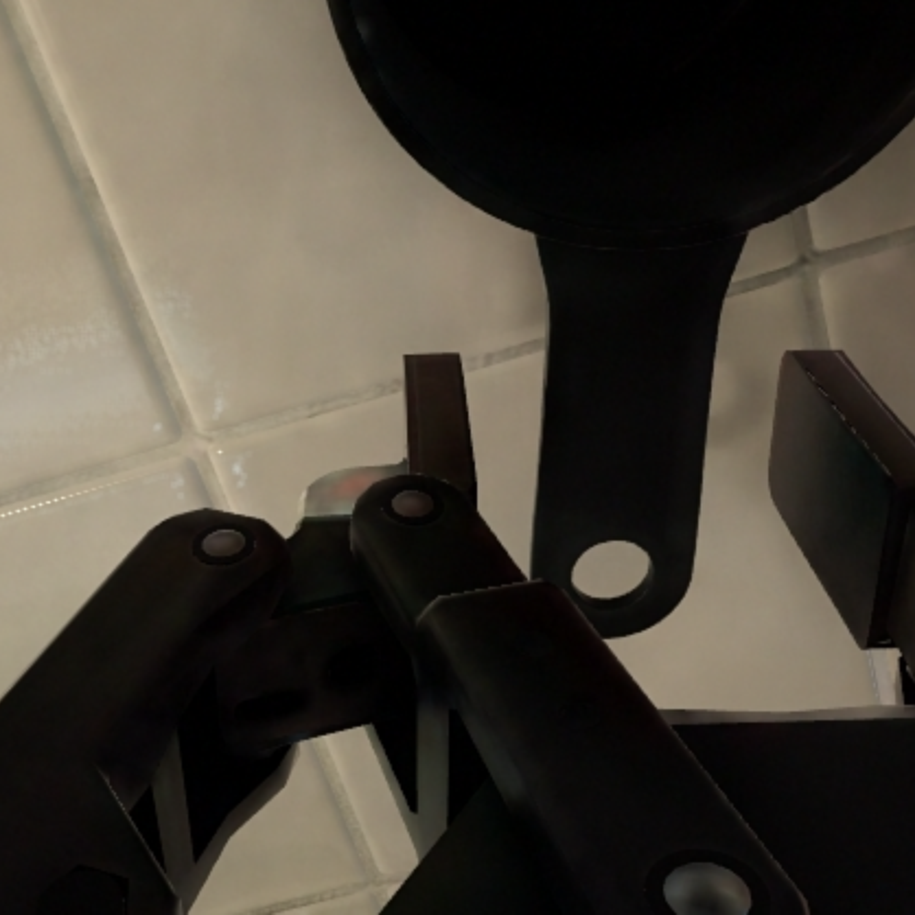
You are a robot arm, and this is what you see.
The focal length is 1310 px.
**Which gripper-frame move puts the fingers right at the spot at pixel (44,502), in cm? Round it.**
left by 9 cm, down by 4 cm, forward by 5 cm

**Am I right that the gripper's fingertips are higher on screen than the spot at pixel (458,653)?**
yes

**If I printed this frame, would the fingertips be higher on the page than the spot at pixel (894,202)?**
no

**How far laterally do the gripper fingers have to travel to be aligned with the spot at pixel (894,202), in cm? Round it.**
right by 6 cm

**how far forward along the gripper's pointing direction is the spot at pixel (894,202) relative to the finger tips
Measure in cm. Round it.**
roughly 6 cm

